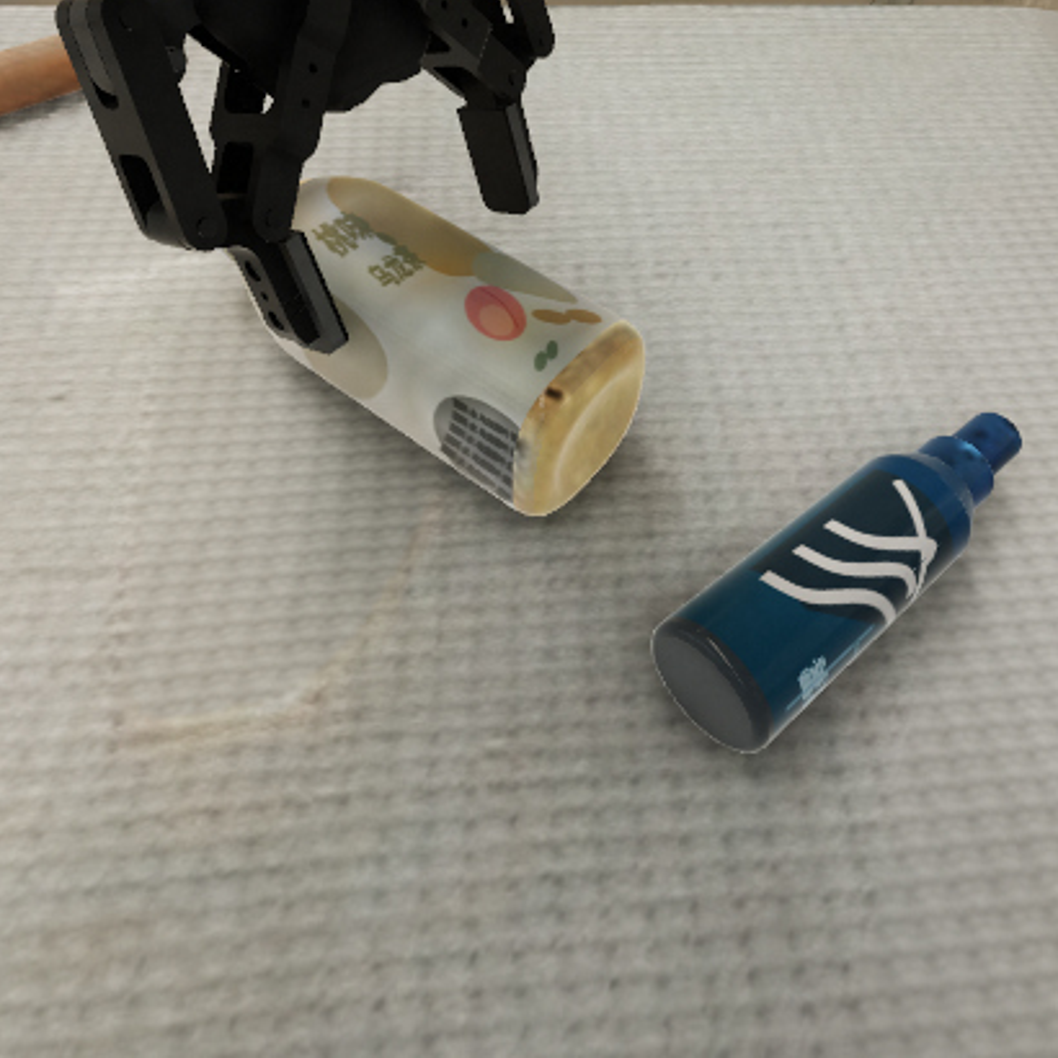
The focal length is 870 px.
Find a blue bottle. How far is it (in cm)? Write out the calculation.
Location: (891, 540)
Edge pixels: (799, 515), (895, 618)
Size in the image = √((895 − 799)² + (618 − 515)²) = 141 px
True size ≈ 3.9 cm
Depth = focal length × true size / size in the image = 870 × 3.9 / 141 = 24.1 cm
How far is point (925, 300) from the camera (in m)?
0.374
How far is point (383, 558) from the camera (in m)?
0.283
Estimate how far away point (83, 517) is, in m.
0.287
